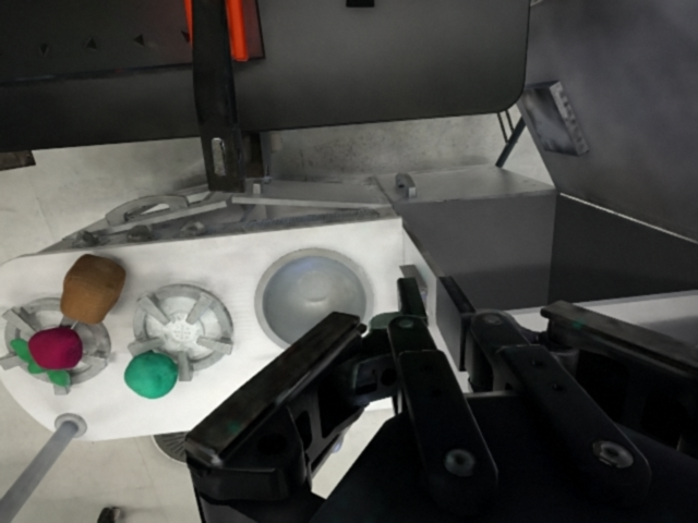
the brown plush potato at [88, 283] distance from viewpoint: 47.7 centimetres
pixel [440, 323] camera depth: 16.7 centimetres
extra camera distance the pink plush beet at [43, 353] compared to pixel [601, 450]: 42.8 centimetres
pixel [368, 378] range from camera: 12.0 centimetres
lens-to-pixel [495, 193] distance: 63.3 centimetres
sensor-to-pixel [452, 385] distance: 9.0 centimetres
